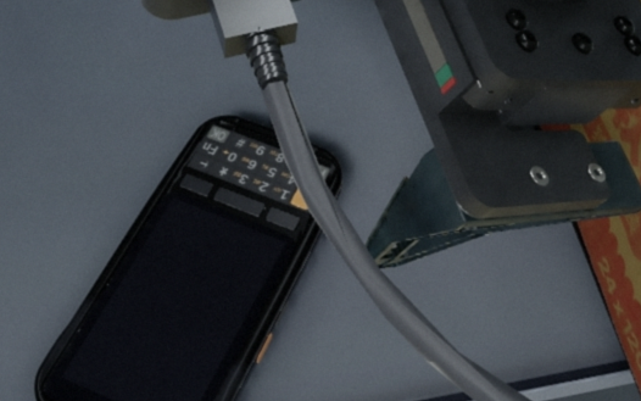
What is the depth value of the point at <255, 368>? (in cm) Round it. 44 cm
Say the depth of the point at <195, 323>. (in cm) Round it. 42 cm
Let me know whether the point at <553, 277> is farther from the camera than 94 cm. No
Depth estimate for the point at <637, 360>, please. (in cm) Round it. 42 cm
